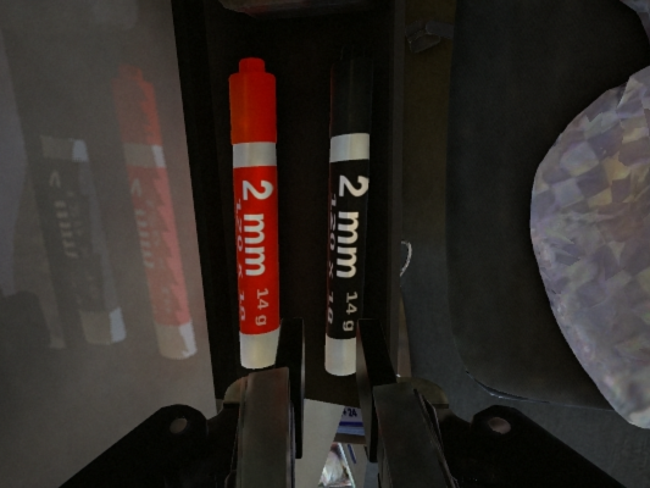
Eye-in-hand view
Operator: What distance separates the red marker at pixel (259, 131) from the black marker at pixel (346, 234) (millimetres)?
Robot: 49
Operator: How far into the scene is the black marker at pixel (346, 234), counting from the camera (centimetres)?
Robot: 17.0
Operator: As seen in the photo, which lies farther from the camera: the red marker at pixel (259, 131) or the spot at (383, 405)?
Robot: red marker at pixel (259, 131)
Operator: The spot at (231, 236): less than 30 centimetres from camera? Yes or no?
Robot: yes
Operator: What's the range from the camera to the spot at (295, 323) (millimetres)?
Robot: 143
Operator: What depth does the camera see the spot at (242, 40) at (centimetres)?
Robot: 17.9
